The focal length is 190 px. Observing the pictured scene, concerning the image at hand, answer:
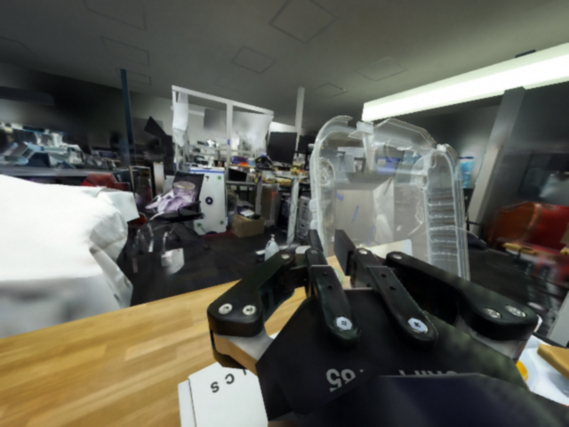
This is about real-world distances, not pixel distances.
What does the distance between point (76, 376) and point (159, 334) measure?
0.366ft

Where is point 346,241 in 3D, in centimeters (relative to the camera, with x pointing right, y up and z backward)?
(4.6, -2.1, -14.0)

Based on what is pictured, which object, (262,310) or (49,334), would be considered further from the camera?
(49,334)

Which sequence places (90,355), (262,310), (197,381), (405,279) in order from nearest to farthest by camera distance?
(262,310) < (405,279) < (197,381) < (90,355)

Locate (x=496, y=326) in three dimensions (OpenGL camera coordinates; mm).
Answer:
(78, -42, -70)

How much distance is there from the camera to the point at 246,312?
0.248ft

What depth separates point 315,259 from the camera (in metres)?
0.112

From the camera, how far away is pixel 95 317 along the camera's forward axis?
399mm

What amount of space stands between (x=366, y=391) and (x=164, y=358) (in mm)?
427

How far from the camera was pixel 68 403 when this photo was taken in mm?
259

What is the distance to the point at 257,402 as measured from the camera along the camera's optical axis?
0.601ft

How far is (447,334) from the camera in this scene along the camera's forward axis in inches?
2.70

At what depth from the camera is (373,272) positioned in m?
0.093

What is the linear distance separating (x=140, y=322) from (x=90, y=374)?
102mm

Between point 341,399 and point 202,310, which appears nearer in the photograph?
point 341,399

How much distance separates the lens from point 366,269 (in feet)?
0.318

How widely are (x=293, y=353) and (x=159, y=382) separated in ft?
1.215
